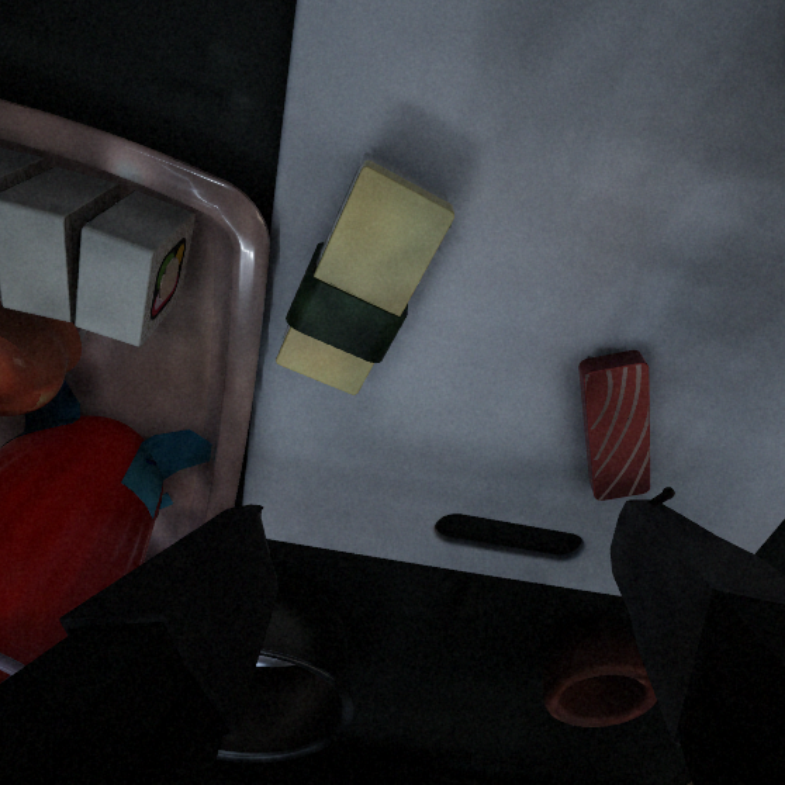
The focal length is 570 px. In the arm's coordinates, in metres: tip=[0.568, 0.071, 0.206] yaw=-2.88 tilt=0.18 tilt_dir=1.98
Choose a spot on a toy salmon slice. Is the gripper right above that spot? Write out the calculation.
Toy salmon slice: pixel (614, 419)
Going straight down, the gripper lands at: (434, 240)
Offset right in the image ≈ 0.075 m
Offset up in the image ≈ -0.076 m
Image right, in the arm's axes = (cos(yaw), sin(yaw)) = (cos(-2.88), sin(-2.88)) = (-0.966, -0.259)
Image up, in the arm's axes = (-sin(yaw), cos(yaw)) = (0.259, -0.966)
Move = offset right × image right + offset up × image up = 0.075 × (-0.966, -0.259) + (-0.076) × (0.259, -0.966) = (-0.092, 0.054) m
Target = tip + move = (0.568, 0.071) + (-0.092, 0.054) = (0.476, 0.125) m
Length of the move = √((-0.092)² + 0.054²) = 0.107 m
Lined up (within 0.02 m)? 0.107 ≥ 0.02, so no
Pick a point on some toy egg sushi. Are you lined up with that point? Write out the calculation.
Toy egg sushi: pixel (343, 327)
Going straight down, the gripper lands at: (434, 240)
Offset right in the image ≈ -0.031 m
Offset up in the image ≈ -0.016 m
Image right, in the arm's axes = (cos(yaw), sin(yaw)) = (cos(-2.88), sin(-2.88)) = (-0.966, -0.259)
Image up, in the arm's axes = (-sin(yaw), cos(yaw)) = (0.259, -0.966)
Move = offset right × image right + offset up × image up = -0.031 × (-0.966, -0.259) + (-0.016) × (0.259, -0.966) = (0.026, 0.023) m
Target = tip + move = (0.568, 0.071) + (0.026, 0.023) = (0.594, 0.094) m
Length of the move = √(0.026² + 0.023²) = 0.035 m
Lined up (within 0.02 m)? 0.035 ≥ 0.02, so no
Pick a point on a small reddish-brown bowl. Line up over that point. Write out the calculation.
Small reddish-brown bowl: pixel (600, 657)
Going straight down, the gripper lands at: (434, 240)
Offset right in the image ≈ 0.090 m
Offset up in the image ≈ -0.238 m
Image right, in the arm's axes = (cos(yaw), sin(yaw)) = (cos(-2.88), sin(-2.88)) = (-0.966, -0.259)
Image up, in the arm's axes = (-sin(yaw), cos(yaw)) = (0.259, -0.966)
Move = offset right × image right + offset up × image up = 0.090 × (-0.966, -0.259) + (-0.238) × (0.259, -0.966) = (-0.149, 0.207) m
Target = tip + move = (0.568, 0.071) + (-0.149, 0.207) = (0.419, 0.278) m
Length of the move = √((-0.149)² + 0.207²) = 0.255 m
Lined up before the move (within 0.02 m)? 0.255 ≥ 0.02, so no
